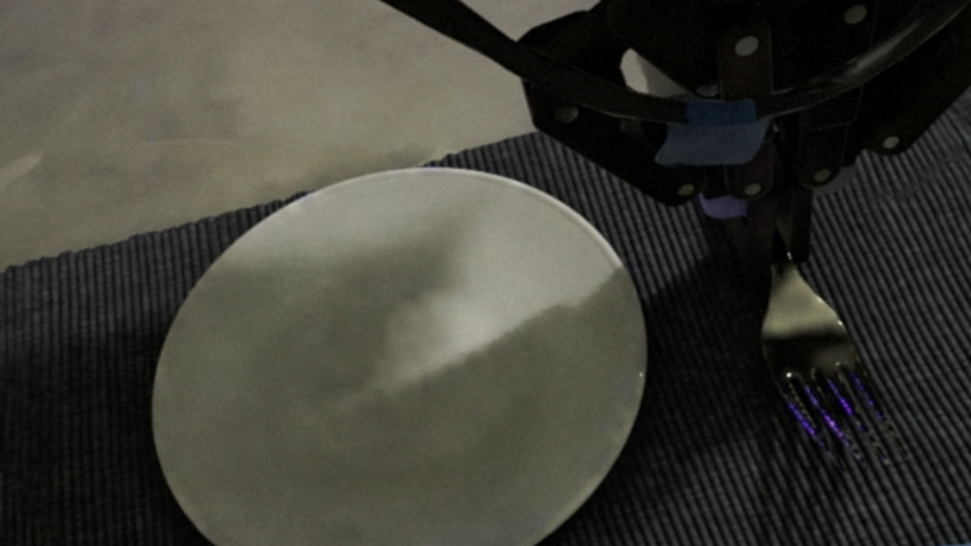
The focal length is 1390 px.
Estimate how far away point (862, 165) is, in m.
0.434
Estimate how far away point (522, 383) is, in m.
0.391
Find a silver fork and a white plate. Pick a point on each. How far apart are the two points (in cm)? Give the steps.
Silver fork: pixel (786, 326), depth ≈ 39.0 cm
White plate: pixel (501, 349), depth ≈ 39.9 cm
Offset across the image ≈ 8.0 cm
Depth offset = 39.9 - 39.0 = 0.9 cm
Total distance = √(offset across the image² + depth offset²) = √(8.0² + 0.9²) = 8.1 cm
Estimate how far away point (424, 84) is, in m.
0.481
